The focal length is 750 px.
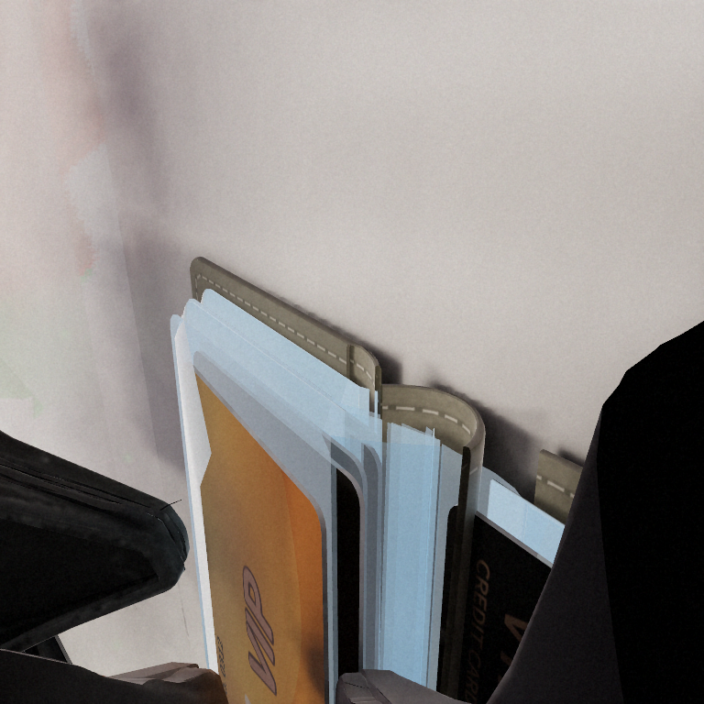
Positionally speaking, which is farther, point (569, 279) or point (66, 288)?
point (66, 288)

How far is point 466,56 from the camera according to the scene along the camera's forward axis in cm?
8.3

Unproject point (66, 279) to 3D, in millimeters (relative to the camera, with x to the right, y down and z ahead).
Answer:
(-97, -25, 255)

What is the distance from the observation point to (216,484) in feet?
0.439

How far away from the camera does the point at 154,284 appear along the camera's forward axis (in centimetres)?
18.4

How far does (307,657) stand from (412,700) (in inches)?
1.76

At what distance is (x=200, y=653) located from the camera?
0.232 metres

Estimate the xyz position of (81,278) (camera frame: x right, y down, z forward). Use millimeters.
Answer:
(-86, -24, 239)

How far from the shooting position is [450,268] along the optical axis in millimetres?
94

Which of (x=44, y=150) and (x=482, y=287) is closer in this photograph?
(x=482, y=287)

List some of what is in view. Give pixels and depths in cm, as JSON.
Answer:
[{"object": "black card", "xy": [348, 645], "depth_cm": 11.1}]

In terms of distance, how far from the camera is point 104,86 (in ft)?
0.587

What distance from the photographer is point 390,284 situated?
4.13 inches

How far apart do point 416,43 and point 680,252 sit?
0.041 metres

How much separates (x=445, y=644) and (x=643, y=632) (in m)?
0.080

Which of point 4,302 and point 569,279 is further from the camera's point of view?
point 4,302

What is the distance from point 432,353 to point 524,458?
1.9cm

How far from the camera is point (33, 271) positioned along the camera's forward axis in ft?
0.971
